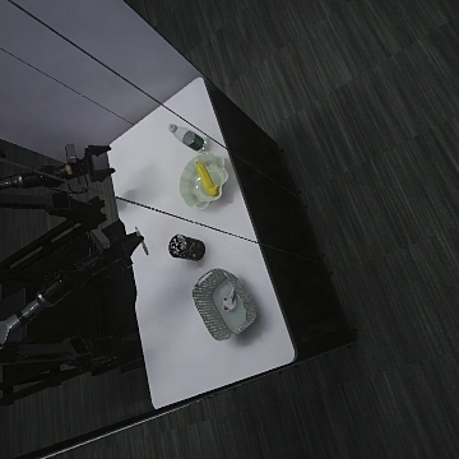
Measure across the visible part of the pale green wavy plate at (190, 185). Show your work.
Physical size ≈ 21.2 cm
Opposite edges: (190, 206), (215, 155)
Size in the image = √((215 − 190)² + (206 − 155)²) = 57 px
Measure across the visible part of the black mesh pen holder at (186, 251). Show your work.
Physical size ≈ 12.6 cm
Opposite edges: (169, 244), (205, 251)
Size in the image = √((205 − 169)² + (251 − 244)²) = 37 px
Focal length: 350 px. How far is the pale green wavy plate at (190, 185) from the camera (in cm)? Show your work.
Distance = focal length × physical size / size in the image = 350 × 21.2 / 57 = 130.2 cm
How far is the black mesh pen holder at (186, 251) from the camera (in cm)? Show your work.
Distance = focal length × physical size / size in the image = 350 × 12.6 / 37 = 119.2 cm
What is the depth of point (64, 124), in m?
1.46
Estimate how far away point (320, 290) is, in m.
1.81
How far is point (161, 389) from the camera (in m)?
1.23
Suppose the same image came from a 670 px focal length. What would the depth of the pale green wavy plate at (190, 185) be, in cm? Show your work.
Distance = focal length × physical size / size in the image = 670 × 21.2 / 57 = 249.2 cm
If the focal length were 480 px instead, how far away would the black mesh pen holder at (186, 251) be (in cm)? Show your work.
Distance = focal length × physical size / size in the image = 480 × 12.6 / 37 = 163.5 cm
